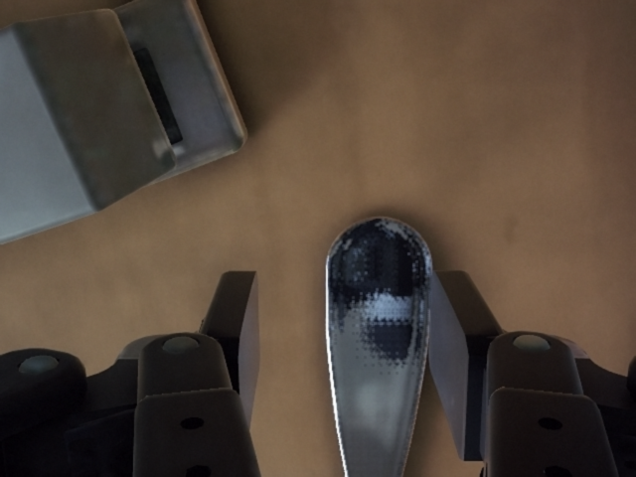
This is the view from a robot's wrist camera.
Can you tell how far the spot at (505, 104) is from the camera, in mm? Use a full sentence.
From the viewpoint of this photo, the spot at (505, 104) is 172 millimetres away.

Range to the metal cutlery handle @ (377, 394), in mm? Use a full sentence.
From where the picture was taken, the metal cutlery handle @ (377, 394) is about 185 millimetres away.

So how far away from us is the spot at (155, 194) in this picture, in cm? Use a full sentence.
Measured from the camera, the spot at (155, 194) is 17.9 centimetres away.

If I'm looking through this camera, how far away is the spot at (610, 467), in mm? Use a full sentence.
The distance between the lens and the spot at (610, 467) is 69 millimetres.

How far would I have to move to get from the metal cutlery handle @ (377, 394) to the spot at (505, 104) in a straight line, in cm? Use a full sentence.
Measured point to point, the metal cutlery handle @ (377, 394) and the spot at (505, 104) are 7.7 centimetres apart.

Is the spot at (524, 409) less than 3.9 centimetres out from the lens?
no

